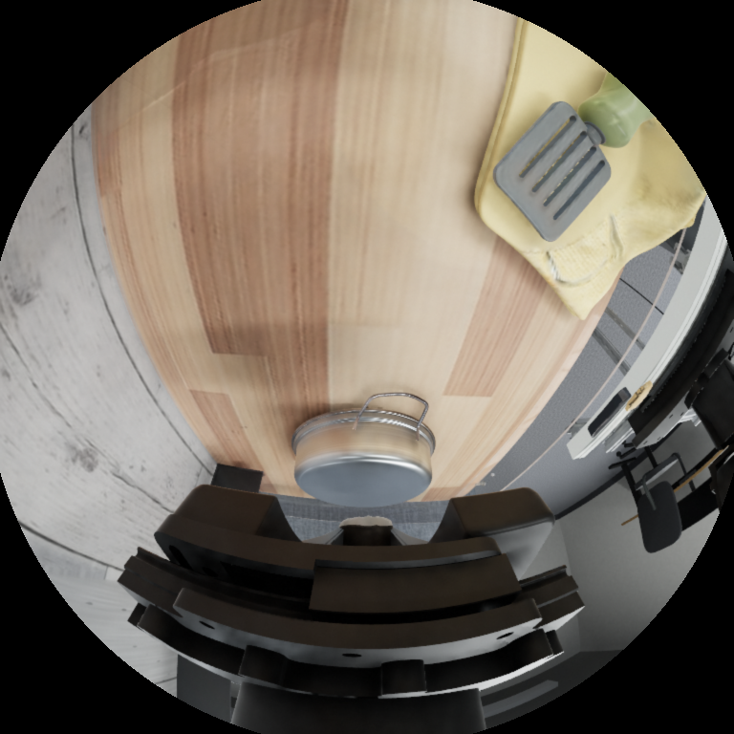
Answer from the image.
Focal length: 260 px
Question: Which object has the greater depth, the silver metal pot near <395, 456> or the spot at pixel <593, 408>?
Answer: The spot at pixel <593, 408>

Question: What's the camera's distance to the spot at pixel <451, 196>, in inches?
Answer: Roughly 2.8 in

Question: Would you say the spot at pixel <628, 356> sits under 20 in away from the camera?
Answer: No

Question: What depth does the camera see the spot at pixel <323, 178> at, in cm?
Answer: Roughly 6.8 cm

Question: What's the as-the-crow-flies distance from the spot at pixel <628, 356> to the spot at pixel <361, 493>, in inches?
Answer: Roughly 60.0 in

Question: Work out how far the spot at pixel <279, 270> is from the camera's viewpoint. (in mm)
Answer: Roughly 90 mm

